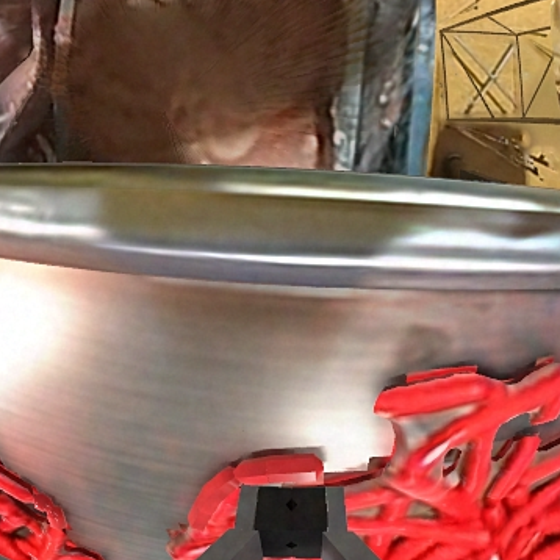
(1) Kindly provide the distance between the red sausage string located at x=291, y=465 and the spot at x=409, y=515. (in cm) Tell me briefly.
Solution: Just about 9 centimeters.
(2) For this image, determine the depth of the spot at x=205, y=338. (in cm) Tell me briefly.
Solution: Estimated at 17 centimeters.
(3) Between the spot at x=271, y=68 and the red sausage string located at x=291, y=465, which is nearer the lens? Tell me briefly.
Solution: It's the red sausage string located at x=291, y=465.
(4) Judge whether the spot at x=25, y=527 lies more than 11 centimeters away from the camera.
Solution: Yes
